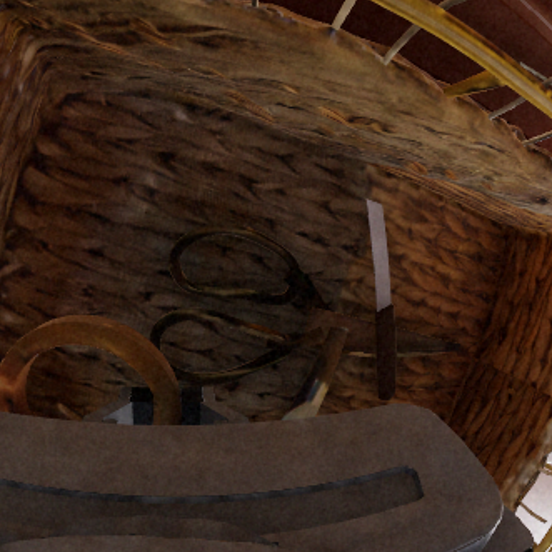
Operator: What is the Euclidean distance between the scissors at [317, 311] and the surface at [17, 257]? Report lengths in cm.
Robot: 19.7
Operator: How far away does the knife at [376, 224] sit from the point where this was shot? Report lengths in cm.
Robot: 22.2
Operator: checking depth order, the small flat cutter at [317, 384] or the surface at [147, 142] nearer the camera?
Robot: surface at [147, 142]
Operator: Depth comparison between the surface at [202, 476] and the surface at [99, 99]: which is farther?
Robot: surface at [99, 99]
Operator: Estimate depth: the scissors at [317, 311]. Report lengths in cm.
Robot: 24.2
